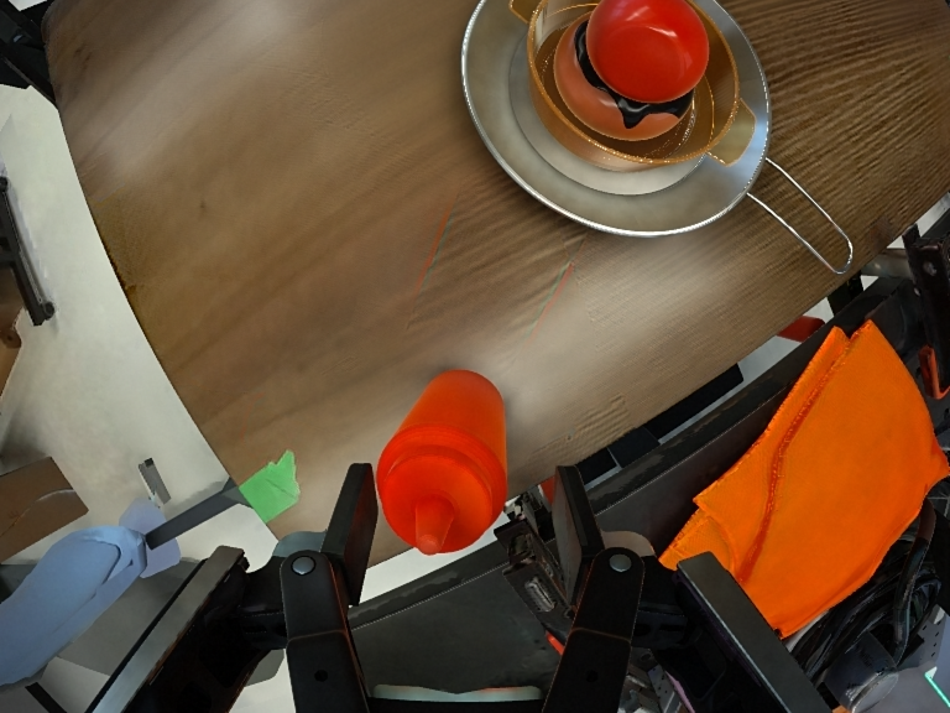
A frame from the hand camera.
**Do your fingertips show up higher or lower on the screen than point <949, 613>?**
The fingertips are higher in the image.

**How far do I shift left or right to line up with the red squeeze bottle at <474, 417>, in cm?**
For the red squeeze bottle at <474, 417>: 0.3 cm right.

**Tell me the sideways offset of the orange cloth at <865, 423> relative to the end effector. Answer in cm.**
Around 20.0 cm right.

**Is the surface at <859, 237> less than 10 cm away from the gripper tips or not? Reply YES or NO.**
NO

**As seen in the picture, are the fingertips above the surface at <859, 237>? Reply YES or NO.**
NO.

